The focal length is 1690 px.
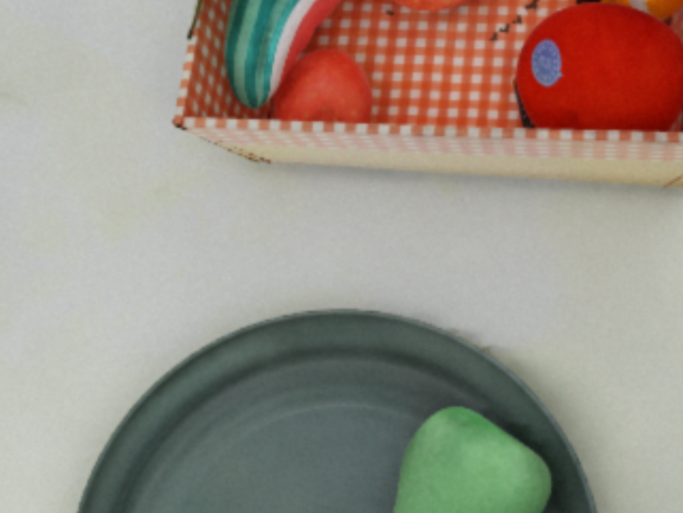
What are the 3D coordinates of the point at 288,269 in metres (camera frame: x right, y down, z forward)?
(-0.028, 0.007, 0.891)

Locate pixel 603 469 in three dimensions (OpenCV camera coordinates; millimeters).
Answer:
(126, 102, 828)

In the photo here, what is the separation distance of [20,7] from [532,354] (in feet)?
1.199

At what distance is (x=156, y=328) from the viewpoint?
88.8 cm

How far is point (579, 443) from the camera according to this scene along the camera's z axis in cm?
83.4

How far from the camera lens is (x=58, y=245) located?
0.915 metres

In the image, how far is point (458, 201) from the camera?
894 millimetres

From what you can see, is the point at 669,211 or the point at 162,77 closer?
the point at 669,211

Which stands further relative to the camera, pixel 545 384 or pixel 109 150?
pixel 109 150

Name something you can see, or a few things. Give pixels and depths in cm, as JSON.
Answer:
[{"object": "green plushie", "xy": [458, 482], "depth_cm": 76.4}, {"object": "red plushie", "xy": [641, 64], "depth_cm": 82.0}]

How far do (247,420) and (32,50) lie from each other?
0.266 meters

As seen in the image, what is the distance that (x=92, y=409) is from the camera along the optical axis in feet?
2.869

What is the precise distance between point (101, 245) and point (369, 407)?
0.177 meters

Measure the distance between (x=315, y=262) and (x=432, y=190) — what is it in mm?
73

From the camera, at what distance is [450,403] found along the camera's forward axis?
84.4 cm

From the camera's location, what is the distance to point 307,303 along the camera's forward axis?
88.2 centimetres

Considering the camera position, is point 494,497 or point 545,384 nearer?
point 494,497

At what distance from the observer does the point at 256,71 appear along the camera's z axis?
85.1cm
